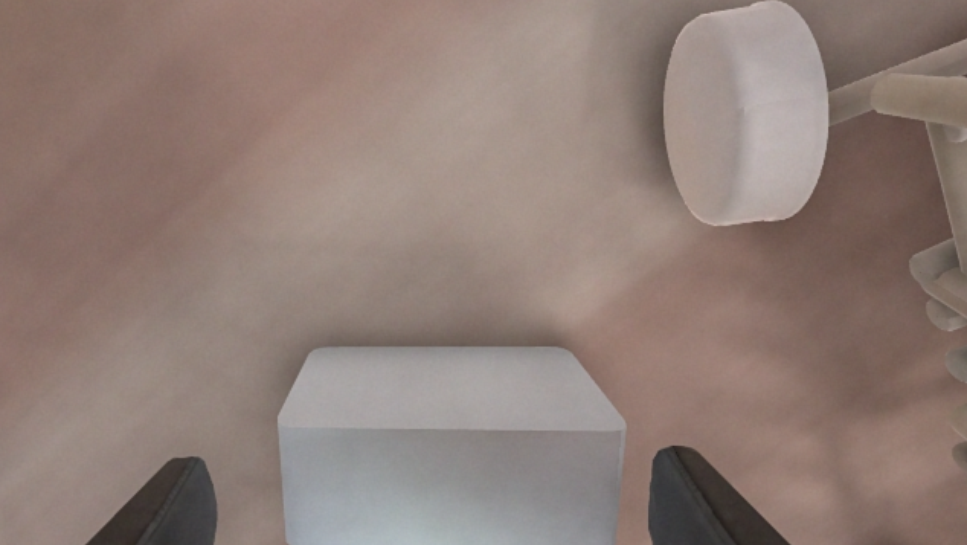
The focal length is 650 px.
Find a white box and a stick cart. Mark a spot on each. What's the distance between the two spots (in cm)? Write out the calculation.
White box: pixel (426, 451), depth ≈ 9.5 cm
Stick cart: pixel (746, 60), depth ≈ 8.3 cm
Difference in the image plane ≈ 6.7 cm
Depth difference = 9.5 − 8.3 = 1.2 cm
Distance = √(difference in the image plane² + depth difference²) = √(6.7² + 1.2²) = 6.8 cm
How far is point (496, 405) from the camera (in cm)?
10.1
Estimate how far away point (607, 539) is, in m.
0.099
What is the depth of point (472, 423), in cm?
9.6
